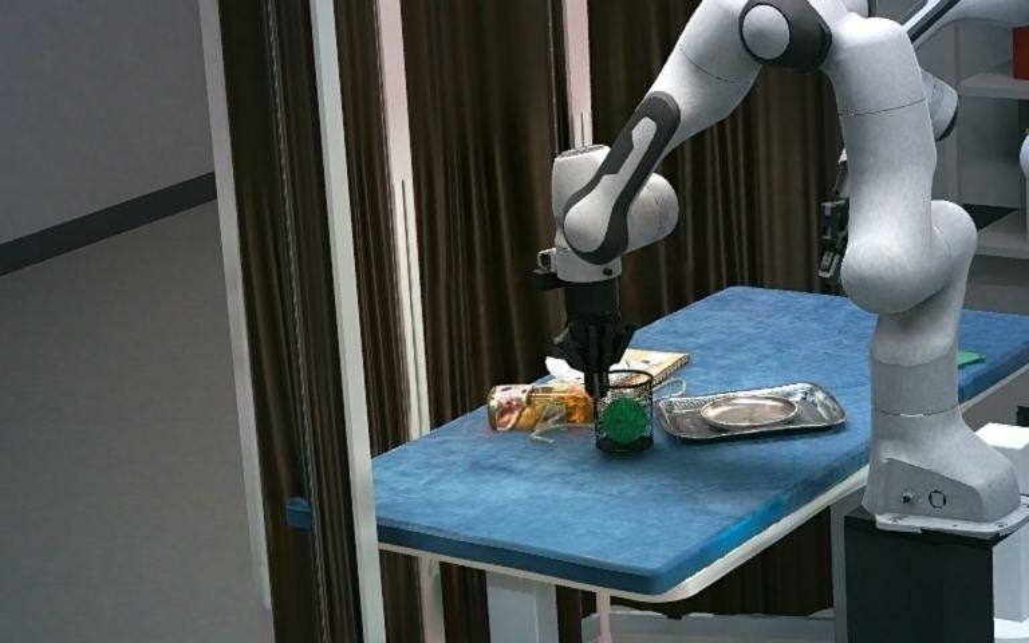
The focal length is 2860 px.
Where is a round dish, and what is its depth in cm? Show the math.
Pixel: (768, 414)
Edge pixels: (701, 412), (795, 412)
Size in the image = 795 - 701 = 94 px
Physical size ≈ 13.9 cm
Distance from the camera = focal length · physical size / size in the image = 2860 · 13.9 / 94 = 422.9 cm
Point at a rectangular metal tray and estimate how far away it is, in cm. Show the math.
Pixel: (671, 414)
Edge pixels: (660, 424), (839, 404)
Size in the image = √((839 - 660)² + (424 - 404)²) = 180 px
Physical size ≈ 25.9 cm
Distance from the camera = focal length · physical size / size in the image = 2860 · 25.9 / 180 = 411.5 cm
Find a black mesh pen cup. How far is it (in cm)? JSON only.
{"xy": [649, 441], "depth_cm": 396.2}
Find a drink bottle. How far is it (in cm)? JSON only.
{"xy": [568, 405], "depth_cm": 406.8}
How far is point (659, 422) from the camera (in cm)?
409.8
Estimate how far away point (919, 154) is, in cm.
351.4
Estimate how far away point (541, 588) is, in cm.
377.7
